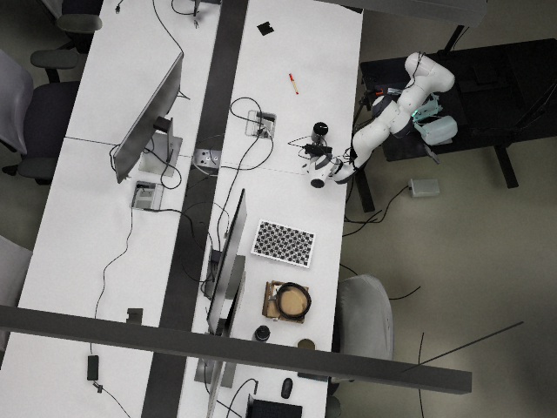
Which lies at the greater depth: the spot at (537,371) or the checkered calibration board at (286,239)? Reply in plain English. -> Measured from the camera, the farther of the spot at (537,371) and the checkered calibration board at (286,239) is the spot at (537,371).
Does the charger at (94,370) fall at a range of less than 20 feet from the camera? True or false? -> true
From the camera, how far is the brown cardboard box at (293,300)? Reply in plain English. -> The camera is separated from the brown cardboard box at (293,300) by 10.3 feet.
Say the depth of the monitor at (141,138). Reply in plain English. -> Judging by eye, the monitor at (141,138) is 9.8 feet from the camera.
Estimate the real-world distance between the monitor at (141,138) and the spot at (480,239). Reply in plain English. -> The monitor at (141,138) and the spot at (480,239) are 7.7 feet apart.
please estimate depth for the spot at (110,413)
Reply in plain English. -> In camera coordinates, the spot at (110,413) has a depth of 9.6 feet.
Estimate the camera's range to the spot at (182,235). Reply in plain English. -> The spot at (182,235) is at a depth of 13.2 feet.
For this image, is the spot at (290,136) less than 5 feet away from the camera? True or false? -> false
